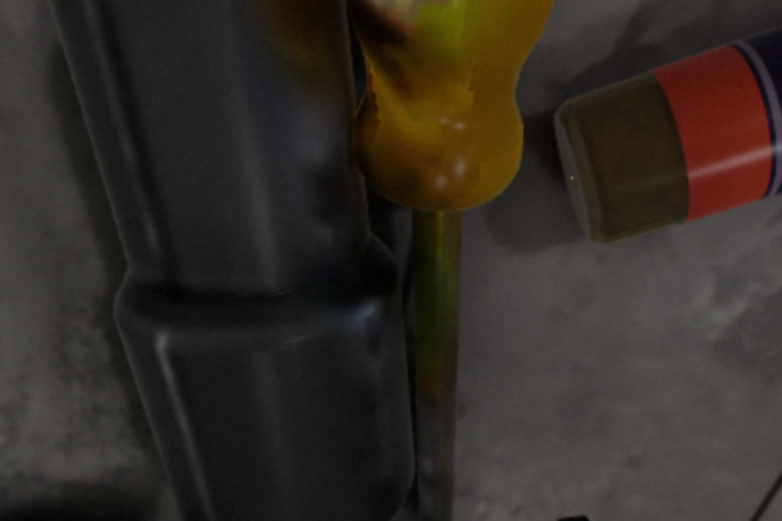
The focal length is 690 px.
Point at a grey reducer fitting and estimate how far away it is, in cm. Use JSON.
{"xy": [241, 265], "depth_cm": 8.4}
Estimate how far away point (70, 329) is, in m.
0.132
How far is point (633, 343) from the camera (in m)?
0.136
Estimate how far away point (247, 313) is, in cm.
8.6
